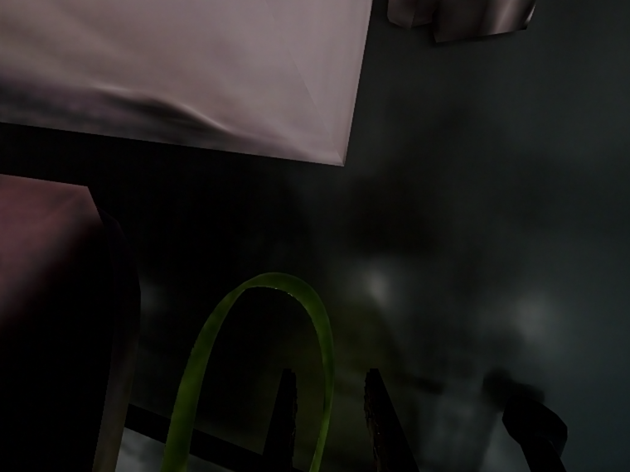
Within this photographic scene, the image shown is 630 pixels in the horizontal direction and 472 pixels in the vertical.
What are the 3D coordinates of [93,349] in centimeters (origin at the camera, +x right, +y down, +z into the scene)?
(-9.6, 4.9, 9.9)

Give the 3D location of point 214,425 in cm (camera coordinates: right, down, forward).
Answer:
(-14.9, 27.8, 33.8)

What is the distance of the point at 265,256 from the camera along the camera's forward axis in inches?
11.40

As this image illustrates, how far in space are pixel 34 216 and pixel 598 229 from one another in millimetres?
393

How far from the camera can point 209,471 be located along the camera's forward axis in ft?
1.15

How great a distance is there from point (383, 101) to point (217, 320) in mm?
254

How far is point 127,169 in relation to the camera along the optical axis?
1.040ft

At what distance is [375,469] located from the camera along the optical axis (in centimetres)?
29.3

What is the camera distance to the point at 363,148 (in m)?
0.25

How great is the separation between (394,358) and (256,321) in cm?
17.7

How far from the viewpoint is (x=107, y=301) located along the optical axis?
0.330ft

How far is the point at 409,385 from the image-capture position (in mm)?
271

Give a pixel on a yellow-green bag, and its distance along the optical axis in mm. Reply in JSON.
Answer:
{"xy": [201, 347], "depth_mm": 133}

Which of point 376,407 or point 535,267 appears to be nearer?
point 376,407

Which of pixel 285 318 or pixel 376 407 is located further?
pixel 285 318

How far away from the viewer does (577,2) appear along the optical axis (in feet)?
0.66
